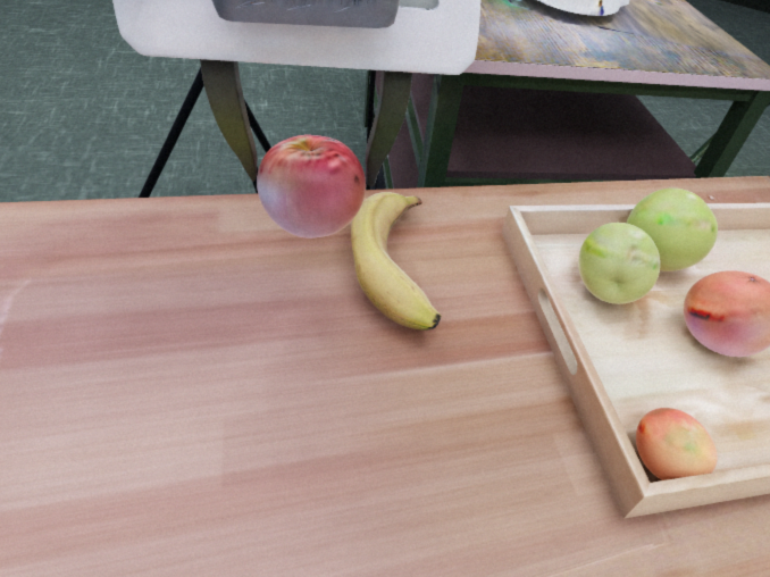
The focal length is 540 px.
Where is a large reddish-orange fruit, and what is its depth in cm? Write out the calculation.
Pixel: (753, 303)
Edges: (735, 270), (735, 356)
Apparent size = 356 - 270 = 86 px
Real size ~ 7.2 cm
Depth = focal length * real size / apparent size = 540 * 7.2 / 86 = 45.2 cm
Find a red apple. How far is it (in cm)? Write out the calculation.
Pixel: (309, 190)
Edges: (256, 186), (365, 186)
Apparent size = 365 - 256 = 109 px
Real size ~ 7.5 cm
Depth = focal length * real size / apparent size = 540 * 7.5 / 109 = 37.2 cm
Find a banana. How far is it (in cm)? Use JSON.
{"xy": [404, 301], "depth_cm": 43.2}
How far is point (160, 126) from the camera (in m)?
1.45
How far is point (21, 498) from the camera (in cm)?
31.8
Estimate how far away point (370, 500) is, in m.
0.35
